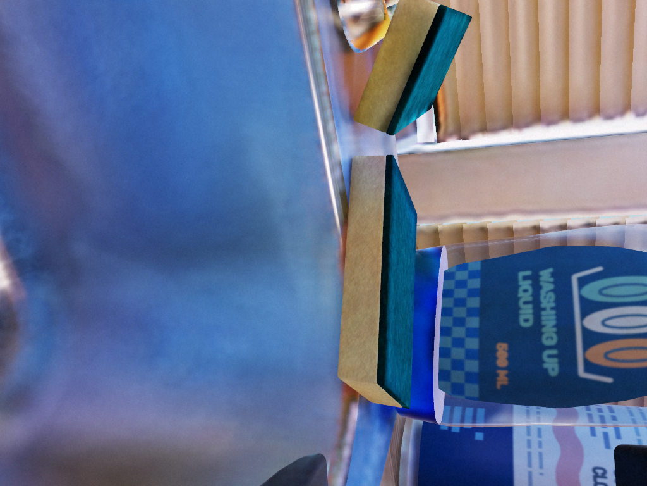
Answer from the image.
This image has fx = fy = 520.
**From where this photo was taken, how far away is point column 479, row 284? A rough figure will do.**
27 cm

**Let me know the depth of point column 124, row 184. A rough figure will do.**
24 cm

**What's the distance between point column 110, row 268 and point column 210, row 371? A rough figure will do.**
7 cm

